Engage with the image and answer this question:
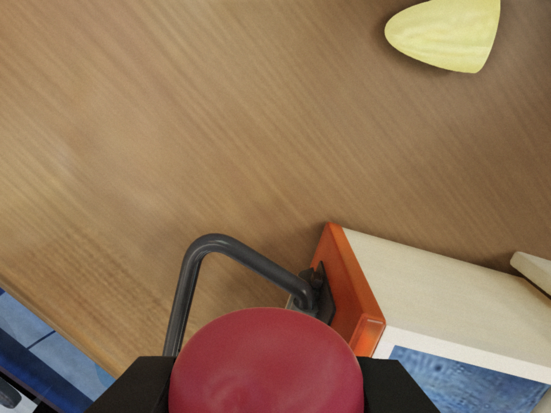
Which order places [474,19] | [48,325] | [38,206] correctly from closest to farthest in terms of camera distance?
[474,19]
[38,206]
[48,325]

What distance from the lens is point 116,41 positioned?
17.5 centimetres

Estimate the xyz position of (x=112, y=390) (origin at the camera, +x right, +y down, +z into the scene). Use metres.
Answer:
(-0.033, 0.037, 0.078)

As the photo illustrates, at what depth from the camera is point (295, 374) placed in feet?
0.255

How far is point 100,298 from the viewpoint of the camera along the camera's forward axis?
217 millimetres

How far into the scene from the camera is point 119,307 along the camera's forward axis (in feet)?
0.718

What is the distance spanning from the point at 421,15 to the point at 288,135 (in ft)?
0.248

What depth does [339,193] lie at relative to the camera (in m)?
0.199

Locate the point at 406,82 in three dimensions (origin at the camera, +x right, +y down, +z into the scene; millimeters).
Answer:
(62, -59, 182)

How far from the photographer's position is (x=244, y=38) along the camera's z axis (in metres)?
0.176

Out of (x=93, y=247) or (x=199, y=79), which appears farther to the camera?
(x=93, y=247)

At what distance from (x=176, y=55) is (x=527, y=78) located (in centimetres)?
16.6

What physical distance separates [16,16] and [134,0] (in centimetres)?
5.4

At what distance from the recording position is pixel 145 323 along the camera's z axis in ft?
0.730

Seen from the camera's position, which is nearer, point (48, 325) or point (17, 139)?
point (17, 139)

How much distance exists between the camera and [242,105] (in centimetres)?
18.5

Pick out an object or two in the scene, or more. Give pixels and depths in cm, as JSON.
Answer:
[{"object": "drawer cabinet", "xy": [537, 270], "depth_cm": 19.0}]

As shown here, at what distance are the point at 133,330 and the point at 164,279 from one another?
1.56 inches
